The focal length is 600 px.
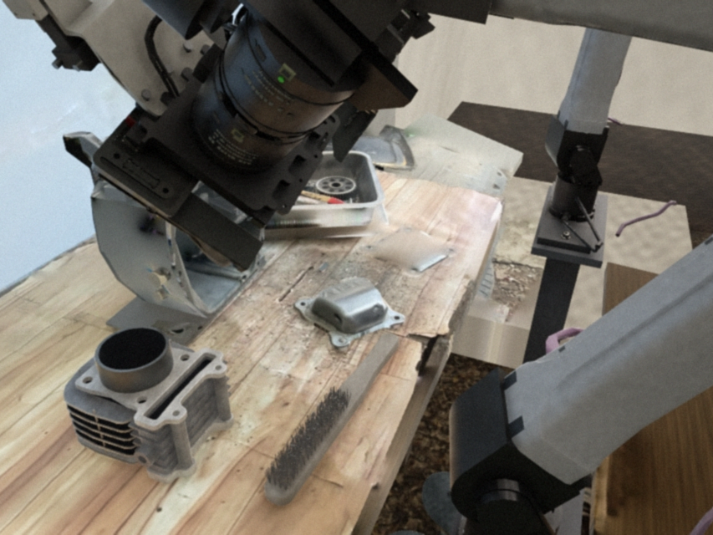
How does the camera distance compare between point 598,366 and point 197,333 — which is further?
point 197,333

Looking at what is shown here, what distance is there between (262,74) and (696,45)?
0.569 feet

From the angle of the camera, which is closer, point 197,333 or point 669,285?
point 669,285

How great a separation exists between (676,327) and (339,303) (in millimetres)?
419

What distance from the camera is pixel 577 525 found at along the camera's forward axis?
477 mm

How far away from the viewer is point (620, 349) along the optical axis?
319 mm

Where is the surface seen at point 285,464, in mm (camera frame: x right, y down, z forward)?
(-58, 160, 487)

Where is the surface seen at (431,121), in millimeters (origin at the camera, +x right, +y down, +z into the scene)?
(219, -425, 1741)

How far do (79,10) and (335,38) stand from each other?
146 millimetres

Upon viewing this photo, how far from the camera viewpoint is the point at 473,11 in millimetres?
223

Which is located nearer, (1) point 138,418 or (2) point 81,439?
(1) point 138,418

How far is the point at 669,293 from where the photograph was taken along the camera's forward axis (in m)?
0.310

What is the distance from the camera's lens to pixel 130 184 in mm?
321

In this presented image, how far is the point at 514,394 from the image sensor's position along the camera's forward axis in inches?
14.53

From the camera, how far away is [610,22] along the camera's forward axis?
0.230m

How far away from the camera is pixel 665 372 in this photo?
31.1 centimetres

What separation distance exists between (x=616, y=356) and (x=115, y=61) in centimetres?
30.2
